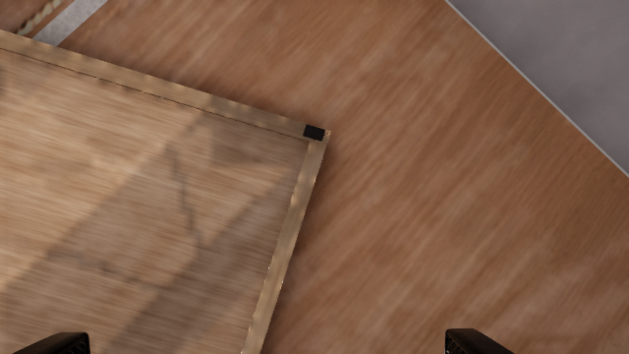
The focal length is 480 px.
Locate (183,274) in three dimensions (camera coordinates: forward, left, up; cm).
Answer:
(23.1, 6.3, -4.7)

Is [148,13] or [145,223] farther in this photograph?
[148,13]

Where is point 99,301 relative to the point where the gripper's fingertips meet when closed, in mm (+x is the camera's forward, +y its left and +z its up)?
(109, 90, -13)

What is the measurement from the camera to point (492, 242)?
270 millimetres

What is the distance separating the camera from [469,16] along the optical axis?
0.930 feet

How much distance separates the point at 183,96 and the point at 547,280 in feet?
0.73

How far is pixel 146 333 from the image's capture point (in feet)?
0.74

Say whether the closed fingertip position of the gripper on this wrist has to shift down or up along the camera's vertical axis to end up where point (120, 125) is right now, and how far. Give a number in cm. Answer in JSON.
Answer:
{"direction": "up", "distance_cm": 7.1}

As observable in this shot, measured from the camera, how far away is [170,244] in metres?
0.23

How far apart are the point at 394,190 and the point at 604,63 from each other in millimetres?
120

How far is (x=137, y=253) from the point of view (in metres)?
0.23

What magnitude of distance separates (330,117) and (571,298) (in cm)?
16.9

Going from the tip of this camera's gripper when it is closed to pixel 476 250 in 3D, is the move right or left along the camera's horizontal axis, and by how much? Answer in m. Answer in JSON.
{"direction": "right", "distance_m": 0.101}

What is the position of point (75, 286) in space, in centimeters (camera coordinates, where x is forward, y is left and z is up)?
(22.5, 11.2, -5.1)

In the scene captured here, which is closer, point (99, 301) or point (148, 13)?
point (99, 301)

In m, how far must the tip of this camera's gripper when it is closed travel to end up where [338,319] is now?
0.15

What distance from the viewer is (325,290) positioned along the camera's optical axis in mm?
258

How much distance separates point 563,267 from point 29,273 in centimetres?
27.8

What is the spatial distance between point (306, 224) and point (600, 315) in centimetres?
17.4

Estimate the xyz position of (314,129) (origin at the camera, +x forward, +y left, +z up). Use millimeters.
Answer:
(242, 0, 24)

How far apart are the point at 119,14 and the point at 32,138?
0.08 m

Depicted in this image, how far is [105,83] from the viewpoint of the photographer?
9.37 inches

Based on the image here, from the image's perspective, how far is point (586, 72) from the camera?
0.815 ft

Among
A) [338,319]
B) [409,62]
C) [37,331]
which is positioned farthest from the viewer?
[409,62]

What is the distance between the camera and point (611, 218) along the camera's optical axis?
27.9 cm

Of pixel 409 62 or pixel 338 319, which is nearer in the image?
pixel 338 319

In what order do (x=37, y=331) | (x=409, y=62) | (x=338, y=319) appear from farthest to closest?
(x=409, y=62) → (x=338, y=319) → (x=37, y=331)
